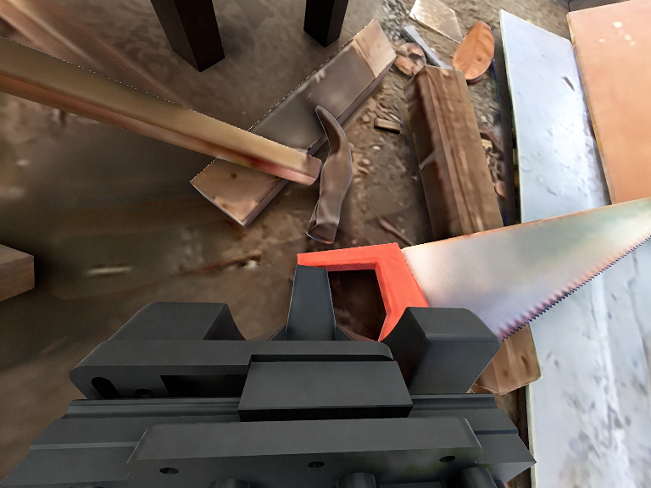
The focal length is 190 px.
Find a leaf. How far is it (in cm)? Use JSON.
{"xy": [475, 50], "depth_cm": 35.8}
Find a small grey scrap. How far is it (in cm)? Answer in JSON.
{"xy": [424, 46], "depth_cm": 35.2}
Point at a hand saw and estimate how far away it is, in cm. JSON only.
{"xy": [562, 257], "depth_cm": 18.2}
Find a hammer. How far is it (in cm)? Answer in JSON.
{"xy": [130, 109], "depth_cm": 12.4}
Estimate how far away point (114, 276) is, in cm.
16.5
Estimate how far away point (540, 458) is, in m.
0.191
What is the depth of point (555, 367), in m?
0.219
